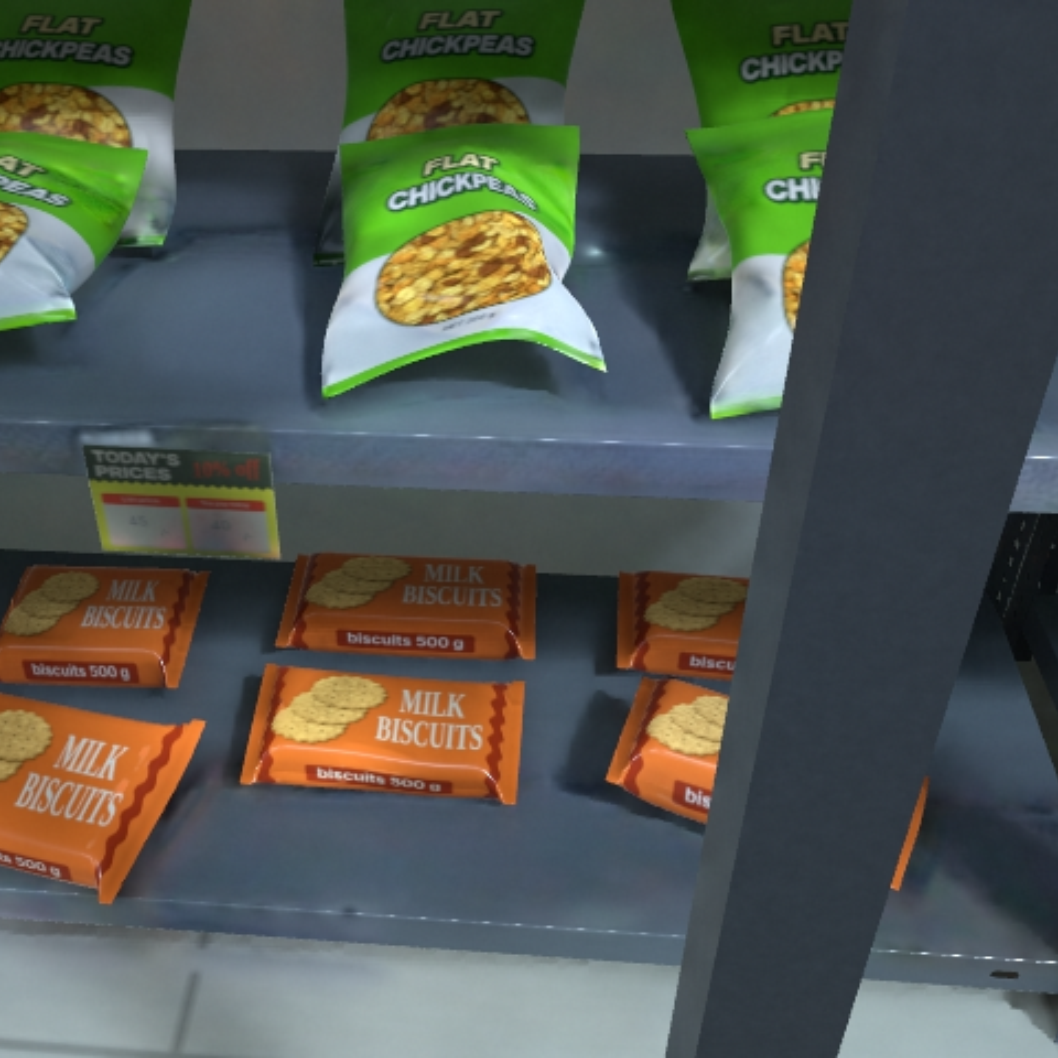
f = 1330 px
Input: Give your best guess for how wide the orange biscuit pack at pixel (120, 613) is. (Unit: m) Number only.
Output: 0.155
